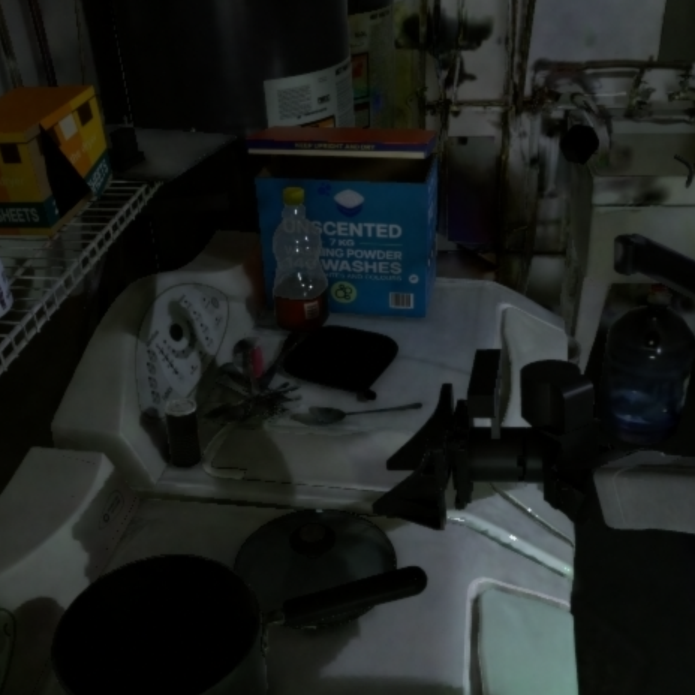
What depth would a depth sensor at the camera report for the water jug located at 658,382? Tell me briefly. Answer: Maybe 247.7 cm.
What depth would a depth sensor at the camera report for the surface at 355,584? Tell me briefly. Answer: Maybe 78.5 cm.
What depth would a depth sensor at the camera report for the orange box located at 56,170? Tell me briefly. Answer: Maybe 106.5 cm.
